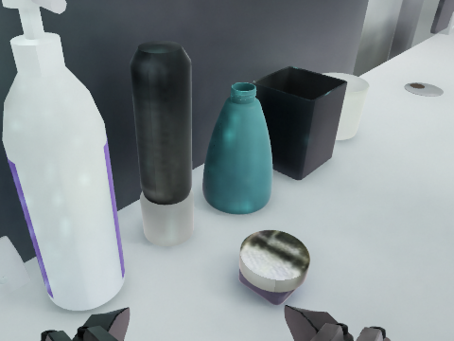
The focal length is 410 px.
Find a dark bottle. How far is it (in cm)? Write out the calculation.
Position in the image: (172, 220)
Opposite edges: (137, 144), (191, 142)
Size in pixels = √((191 − 137)² + (144 − 142)²) = 54 px
True size ≈ 5.0 cm
Depth = focal length × true size ÷ size in pixels = 410 × 5.0 ÷ 54 = 38.0 cm
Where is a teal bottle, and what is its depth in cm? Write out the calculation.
Position in the image: (231, 172)
Opposite edges: (237, 83), (237, 215)
Size in pixels = 215 − 83 = 132 px
True size ≈ 14.4 cm
Depth = focal length × true size ÷ size in pixels = 410 × 14.4 ÷ 132 = 44.7 cm
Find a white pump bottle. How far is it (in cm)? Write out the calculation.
Position in the image: (71, 193)
Opposite edges: (7, 161), (107, 144)
Size in pixels = √((107 − 7)² + (161 − 144)²) = 101 px
True size ≈ 6.8 cm
Depth = focal length × true size ÷ size in pixels = 410 × 6.8 ÷ 101 = 27.6 cm
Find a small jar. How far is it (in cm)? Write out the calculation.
Position in the image: (274, 260)
Opposite edges: (242, 242), (302, 283)
Size in pixels = √((302 − 242)² + (283 − 242)²) = 73 px
True size ≈ 6.2 cm
Depth = focal length × true size ÷ size in pixels = 410 × 6.2 ÷ 73 = 34.8 cm
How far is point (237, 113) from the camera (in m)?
0.41
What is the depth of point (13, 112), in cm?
26.0
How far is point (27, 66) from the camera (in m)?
0.25
